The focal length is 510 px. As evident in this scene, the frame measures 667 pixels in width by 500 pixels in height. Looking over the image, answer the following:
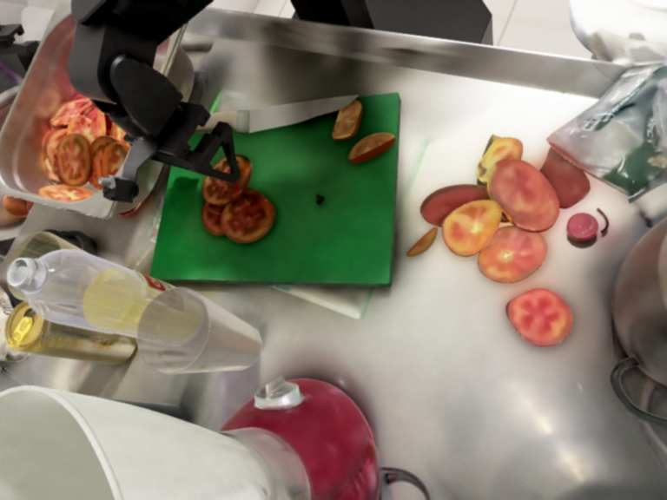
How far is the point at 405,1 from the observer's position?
4.910 ft

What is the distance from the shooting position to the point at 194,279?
2.165 feet

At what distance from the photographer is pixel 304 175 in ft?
2.143

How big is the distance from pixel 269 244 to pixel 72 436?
358 millimetres

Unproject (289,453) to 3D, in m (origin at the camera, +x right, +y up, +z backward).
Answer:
(-0.036, -0.166, -0.416)

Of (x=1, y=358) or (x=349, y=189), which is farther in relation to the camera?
(x=1, y=358)

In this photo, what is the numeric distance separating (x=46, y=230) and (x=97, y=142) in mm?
157

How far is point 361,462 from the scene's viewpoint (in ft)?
1.564

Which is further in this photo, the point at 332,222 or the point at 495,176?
the point at 332,222

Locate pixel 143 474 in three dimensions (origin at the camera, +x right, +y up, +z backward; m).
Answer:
(-0.089, -0.105, -0.237)

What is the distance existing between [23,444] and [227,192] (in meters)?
0.419

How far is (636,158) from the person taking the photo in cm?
51.0

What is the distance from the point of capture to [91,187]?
0.787 meters

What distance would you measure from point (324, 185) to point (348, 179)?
3.2 centimetres

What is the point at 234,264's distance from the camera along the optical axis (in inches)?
25.49

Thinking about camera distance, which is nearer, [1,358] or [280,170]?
[280,170]

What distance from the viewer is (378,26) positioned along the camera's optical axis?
4.921ft
